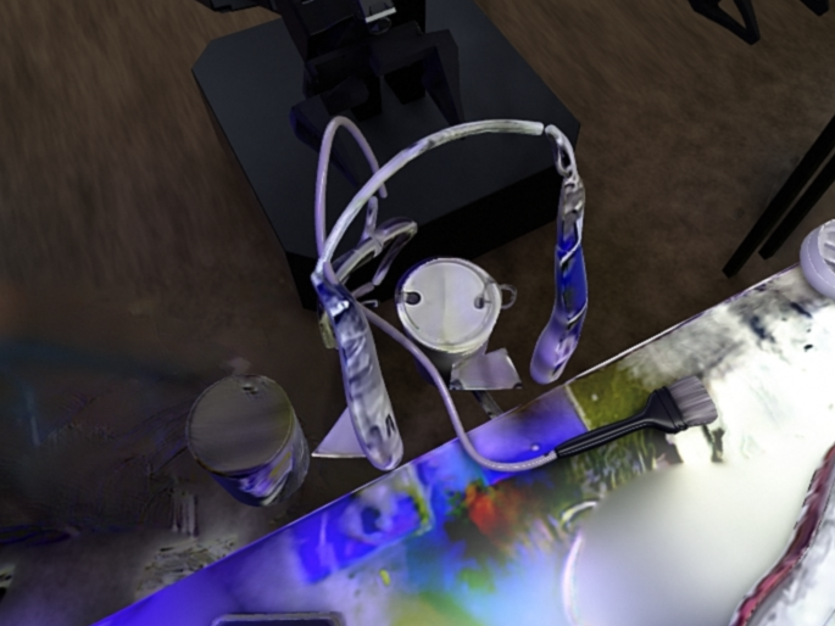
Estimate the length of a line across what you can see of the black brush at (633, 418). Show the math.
Real size ~ 11.5 cm
Edges: (567, 439), (710, 395)
Size in pixels = sqrt((710 - 567)**2 + (439 - 395)**2) = 150 px
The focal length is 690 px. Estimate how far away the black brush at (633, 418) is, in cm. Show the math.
Depth = focal length * real size / size in pixels = 690 * 11.5 / 150 = 52.9 cm
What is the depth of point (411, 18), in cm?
117.6
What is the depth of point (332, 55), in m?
0.55
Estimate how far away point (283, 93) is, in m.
1.34
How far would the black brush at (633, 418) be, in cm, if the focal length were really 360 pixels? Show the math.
Depth = focal length * real size / size in pixels = 360 * 11.5 / 150 = 27.6 cm
